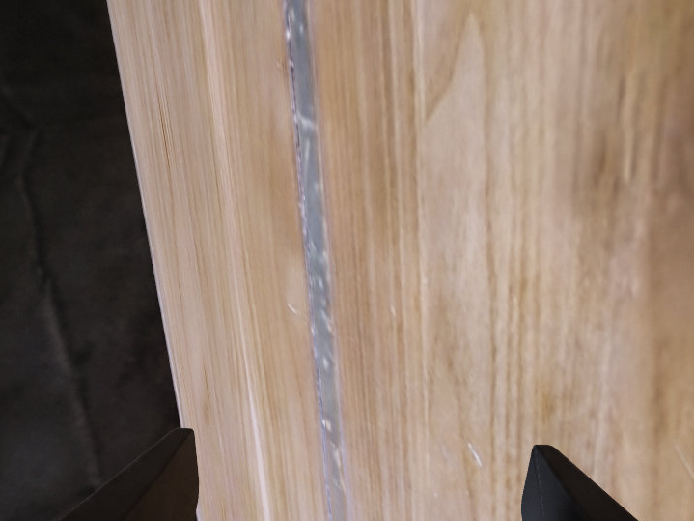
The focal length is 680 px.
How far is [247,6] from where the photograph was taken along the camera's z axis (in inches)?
12.14

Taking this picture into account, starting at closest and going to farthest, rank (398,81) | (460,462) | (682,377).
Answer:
(682,377) → (398,81) → (460,462)

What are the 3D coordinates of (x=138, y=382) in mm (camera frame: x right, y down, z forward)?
(-187, 109, 608)

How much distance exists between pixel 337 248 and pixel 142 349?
0.36 meters

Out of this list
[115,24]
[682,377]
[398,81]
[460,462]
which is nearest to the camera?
[682,377]

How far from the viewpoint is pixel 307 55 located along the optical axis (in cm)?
27.6

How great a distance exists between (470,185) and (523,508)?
4.87 inches

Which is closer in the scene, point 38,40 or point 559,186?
point 559,186

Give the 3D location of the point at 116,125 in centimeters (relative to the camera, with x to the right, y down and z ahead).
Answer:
(-18.1, -10.6, 53.3)

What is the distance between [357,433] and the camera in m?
0.32

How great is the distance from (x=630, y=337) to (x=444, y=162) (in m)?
0.08

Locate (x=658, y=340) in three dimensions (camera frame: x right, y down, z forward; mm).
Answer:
(79, 20, 171)

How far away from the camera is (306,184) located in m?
0.30

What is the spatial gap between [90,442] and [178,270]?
210 millimetres

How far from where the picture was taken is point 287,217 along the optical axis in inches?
12.90

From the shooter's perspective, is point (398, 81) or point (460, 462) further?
point (460, 462)

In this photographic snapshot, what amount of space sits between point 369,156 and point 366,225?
0.03m

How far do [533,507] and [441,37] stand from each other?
150 millimetres

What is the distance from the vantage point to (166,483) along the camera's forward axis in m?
0.09

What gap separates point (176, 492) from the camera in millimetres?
97

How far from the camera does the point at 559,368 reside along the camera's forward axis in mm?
203

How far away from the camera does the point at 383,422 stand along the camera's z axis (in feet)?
0.98
